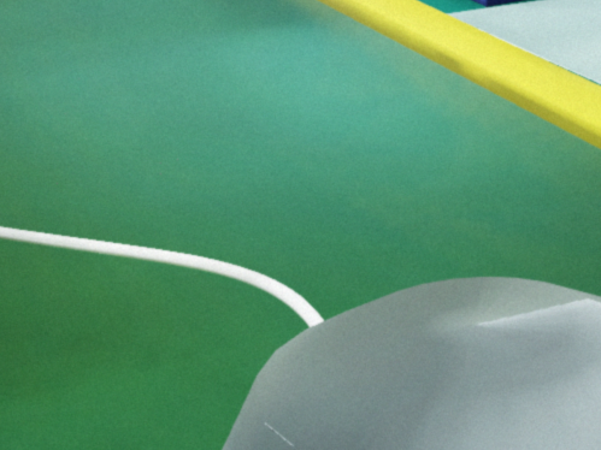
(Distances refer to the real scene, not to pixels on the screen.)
| line length point x=387, y=119 to point x=504, y=220 | 16 cm |
| direct distance point x=230, y=41–point x=145, y=313 | 40 cm |
| point x=230, y=41 depth (from camera) | 108 cm |
| measured depth of point x=423, y=67 | 98 cm |
